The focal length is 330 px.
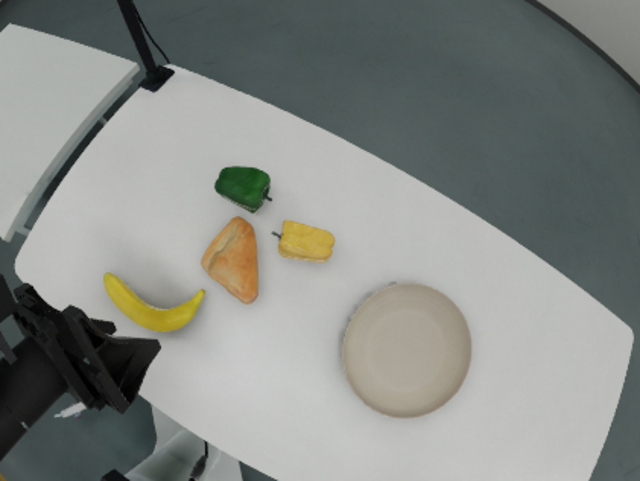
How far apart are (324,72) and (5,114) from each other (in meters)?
1.586

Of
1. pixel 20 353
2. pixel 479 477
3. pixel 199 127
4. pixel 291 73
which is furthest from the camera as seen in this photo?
pixel 291 73

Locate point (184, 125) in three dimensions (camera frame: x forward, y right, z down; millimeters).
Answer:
(605, -280, -237)

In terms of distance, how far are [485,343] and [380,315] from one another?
0.698 ft

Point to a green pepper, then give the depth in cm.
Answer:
(253, 192), 50.3 cm

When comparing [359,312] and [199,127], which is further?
[199,127]

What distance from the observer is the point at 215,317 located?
1.650ft

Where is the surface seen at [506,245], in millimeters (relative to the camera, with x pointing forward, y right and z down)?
(582, 377, 10)

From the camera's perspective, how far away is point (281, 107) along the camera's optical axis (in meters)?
1.597

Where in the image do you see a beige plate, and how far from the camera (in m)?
(392,352), 0.503 m

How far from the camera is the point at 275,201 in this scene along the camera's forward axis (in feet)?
1.869

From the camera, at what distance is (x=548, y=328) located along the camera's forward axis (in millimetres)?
538

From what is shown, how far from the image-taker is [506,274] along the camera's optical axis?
56.4 centimetres

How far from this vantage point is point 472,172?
5.171 feet

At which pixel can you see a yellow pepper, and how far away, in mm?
(320,250), 500 mm

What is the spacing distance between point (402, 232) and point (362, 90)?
4.524 ft

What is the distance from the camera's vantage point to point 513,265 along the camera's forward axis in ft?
1.873

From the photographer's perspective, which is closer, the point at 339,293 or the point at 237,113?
the point at 339,293

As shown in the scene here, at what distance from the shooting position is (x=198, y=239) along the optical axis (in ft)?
1.766

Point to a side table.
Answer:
[3, 140]

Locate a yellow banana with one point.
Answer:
(122, 302)

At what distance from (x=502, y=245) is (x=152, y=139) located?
29.33 inches
